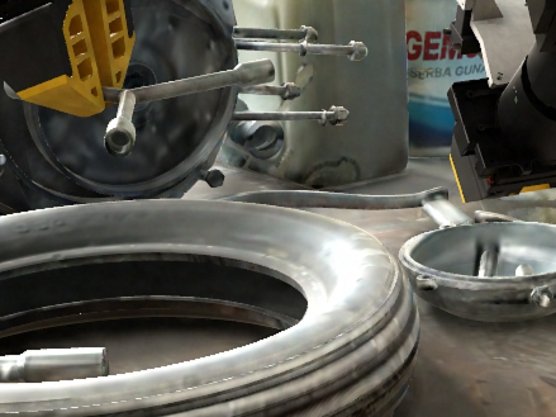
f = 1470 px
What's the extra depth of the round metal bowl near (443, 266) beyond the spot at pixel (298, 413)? 33.6 cm
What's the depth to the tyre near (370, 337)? 78.3 cm
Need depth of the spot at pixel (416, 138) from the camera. 145.0 cm
